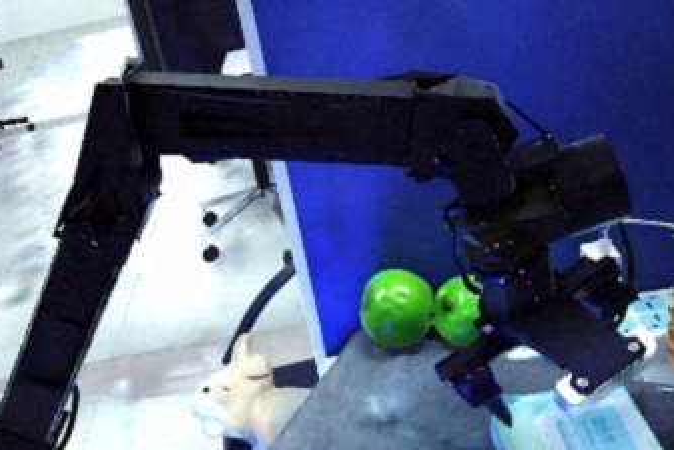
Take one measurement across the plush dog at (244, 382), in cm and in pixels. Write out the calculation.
Physical span ≈ 14.0 cm
Endpoints: (221, 435), (257, 353)
Span in the image = √((257 − 221)² + (435 − 353)²) = 90 px
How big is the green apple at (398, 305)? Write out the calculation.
Physical span ≈ 8.0 cm
Endpoints: (398, 269), (398, 345)
Span in the image = 345 − 269 = 76 px
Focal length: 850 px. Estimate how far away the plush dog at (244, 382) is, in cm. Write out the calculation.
Depth = focal length × physical span / span in the image = 850 × 14.0 / 90 = 132.2 cm
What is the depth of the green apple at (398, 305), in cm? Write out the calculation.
Depth = focal length × physical span / span in the image = 850 × 8.0 / 76 = 89.5 cm
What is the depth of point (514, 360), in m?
0.875
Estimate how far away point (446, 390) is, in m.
0.851
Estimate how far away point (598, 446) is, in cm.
68.6
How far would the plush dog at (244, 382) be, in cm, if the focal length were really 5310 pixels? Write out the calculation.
Depth = focal length × physical span / span in the image = 5310 × 14.0 / 90 = 826.0 cm
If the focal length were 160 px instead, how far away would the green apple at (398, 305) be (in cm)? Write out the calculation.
Depth = focal length × physical span / span in the image = 160 × 8.0 / 76 = 16.8 cm
